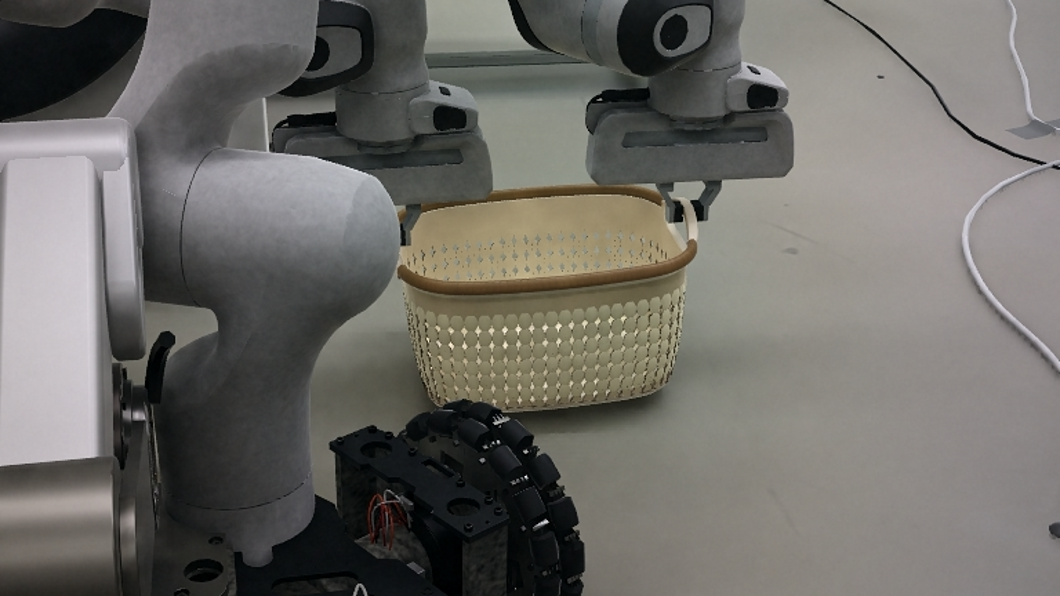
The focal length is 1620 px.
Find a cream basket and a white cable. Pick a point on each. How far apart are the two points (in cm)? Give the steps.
Cream basket: at (468, 322), depth ≈ 150.4 cm
White cable: at (1001, 311), depth ≈ 177.9 cm
Offset across the image ≈ 57.5 cm
Depth offset = 177.9 − 150.4 = 27.5 cm
Straight-line distance = √(offset across the image² + depth offset²) = √(57.5² + 27.5²) = 63.7 cm
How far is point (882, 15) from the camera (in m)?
2.819
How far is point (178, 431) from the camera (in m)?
1.121
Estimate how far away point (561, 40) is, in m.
1.472
